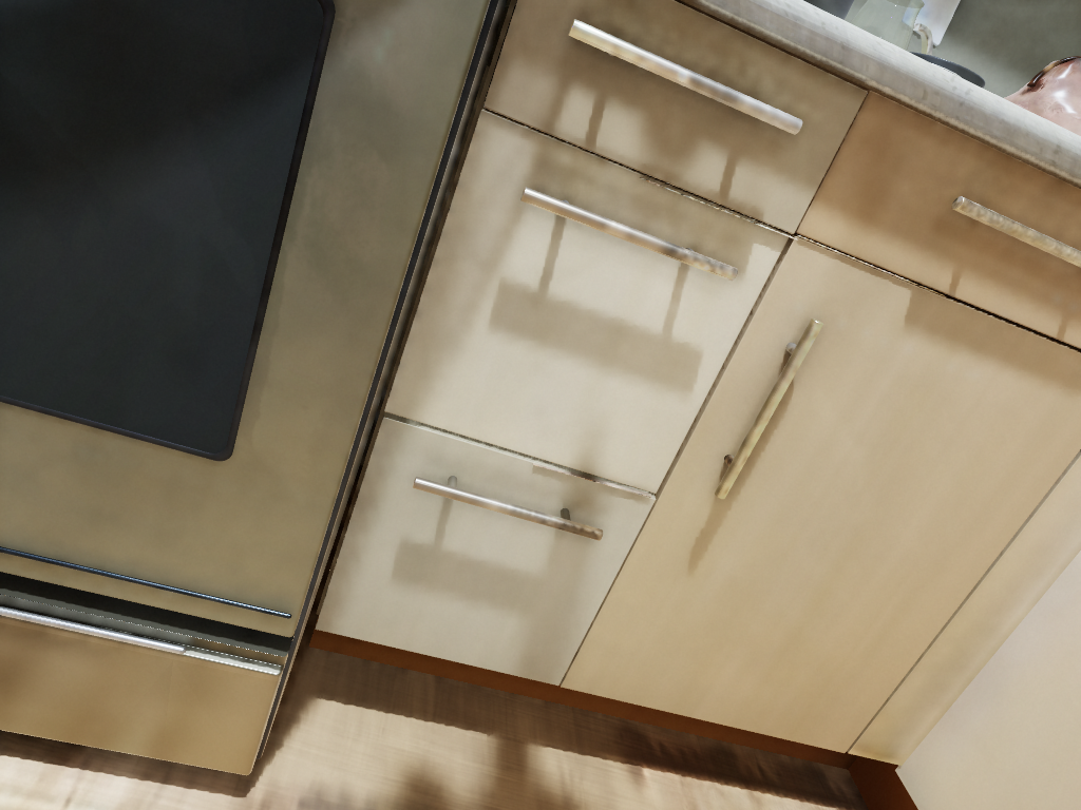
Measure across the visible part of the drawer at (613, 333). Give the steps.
Actual size ≈ 29.4 cm
Edge pixels: (432, 259), (716, 375)
Size in pixels = √((716 - 432)² + (375 - 259)²) = 307 px
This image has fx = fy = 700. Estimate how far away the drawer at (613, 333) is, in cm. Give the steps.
Depth = focal length × actual size / size in pixels = 700 × 29.4 / 307 = 67.0 cm
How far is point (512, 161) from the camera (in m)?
0.589
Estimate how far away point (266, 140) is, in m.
0.458
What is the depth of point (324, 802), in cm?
75.1
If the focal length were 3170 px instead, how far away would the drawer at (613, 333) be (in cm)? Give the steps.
Depth = focal length × actual size / size in pixels = 3170 × 29.4 / 307 = 303.6 cm
